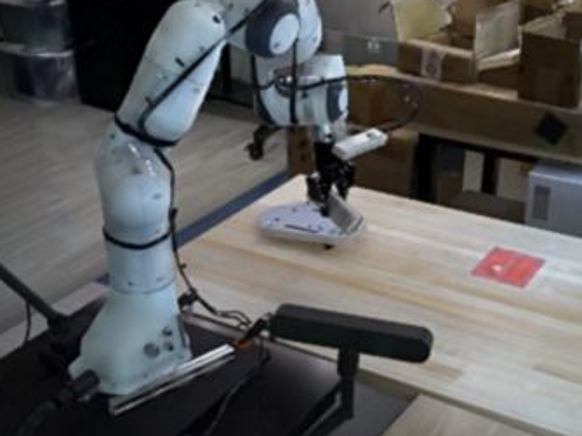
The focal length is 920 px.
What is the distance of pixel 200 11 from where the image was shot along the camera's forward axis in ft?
4.67

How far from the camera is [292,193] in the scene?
2.48 m

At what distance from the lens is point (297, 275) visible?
2067 mm

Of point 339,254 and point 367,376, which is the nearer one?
point 367,376

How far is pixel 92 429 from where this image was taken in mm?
1527

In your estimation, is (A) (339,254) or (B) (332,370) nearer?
(B) (332,370)

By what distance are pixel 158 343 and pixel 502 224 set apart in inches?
40.97

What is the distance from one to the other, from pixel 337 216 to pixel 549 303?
0.49 m

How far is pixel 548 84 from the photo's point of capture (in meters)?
2.68

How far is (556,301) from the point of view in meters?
1.93

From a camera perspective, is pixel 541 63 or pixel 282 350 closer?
pixel 282 350

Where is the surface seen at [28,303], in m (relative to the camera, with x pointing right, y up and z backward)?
(-0.486, -0.159, -1.720)

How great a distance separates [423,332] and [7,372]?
3.380 ft

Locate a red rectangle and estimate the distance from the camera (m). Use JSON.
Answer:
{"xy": [511, 259], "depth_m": 2.102}

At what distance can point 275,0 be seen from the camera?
1448 mm

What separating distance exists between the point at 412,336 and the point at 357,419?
6.160ft

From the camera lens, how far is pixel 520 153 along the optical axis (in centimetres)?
287.7

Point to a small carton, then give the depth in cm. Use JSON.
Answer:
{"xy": [485, 30], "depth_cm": 286.8}

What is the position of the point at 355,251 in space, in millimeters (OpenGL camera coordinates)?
(153, -79, -2167)
